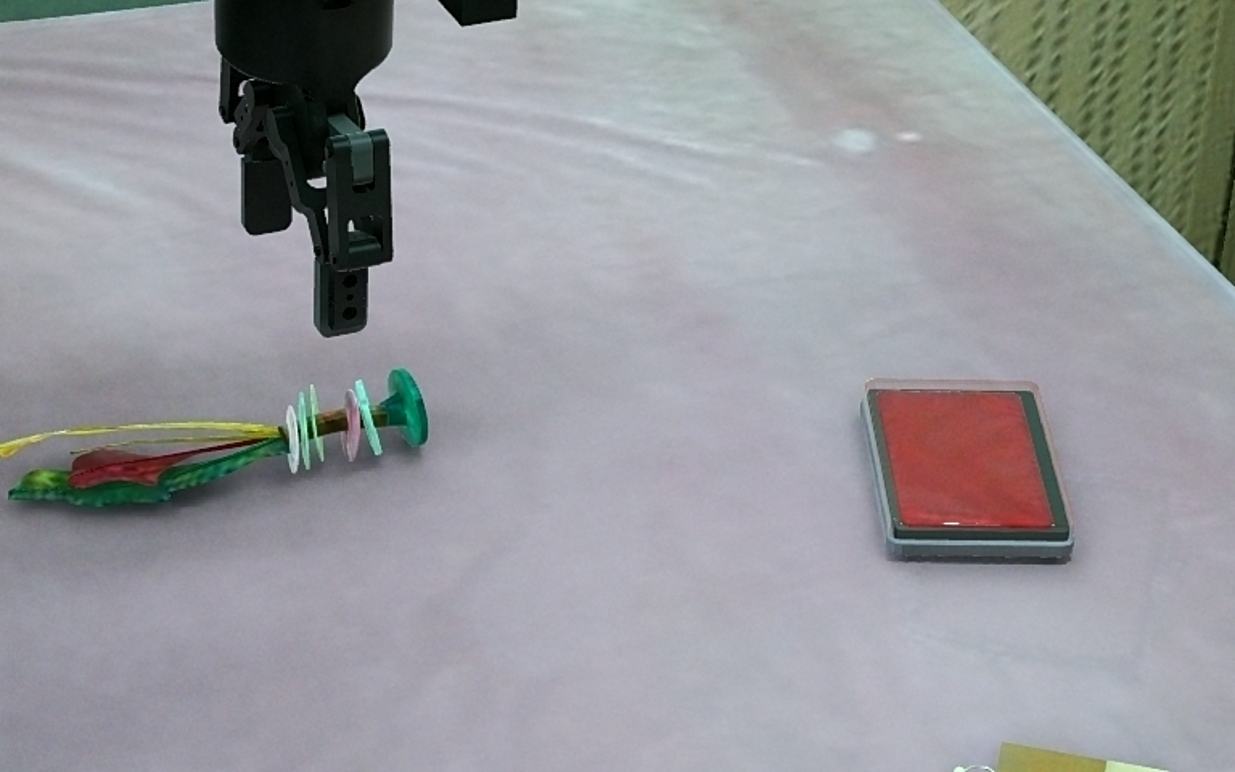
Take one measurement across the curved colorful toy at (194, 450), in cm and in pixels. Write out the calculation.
Actual size ≈ 18.9 cm
Edges: (17, 484), (425, 408)
Size in the image = √((425 - 17)² + (484 - 408)²) = 415 px
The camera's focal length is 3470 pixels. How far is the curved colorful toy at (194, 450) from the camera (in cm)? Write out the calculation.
Distance from the camera = focal length · actual size / size in the image = 3470 · 18.9 / 415 = 158.0 cm
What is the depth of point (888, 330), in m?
1.74
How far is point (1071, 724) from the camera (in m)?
1.47
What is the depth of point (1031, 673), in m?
1.50
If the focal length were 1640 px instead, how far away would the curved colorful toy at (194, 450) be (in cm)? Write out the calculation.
Distance from the camera = focal length · actual size / size in the image = 1640 · 18.9 / 415 = 74.7 cm
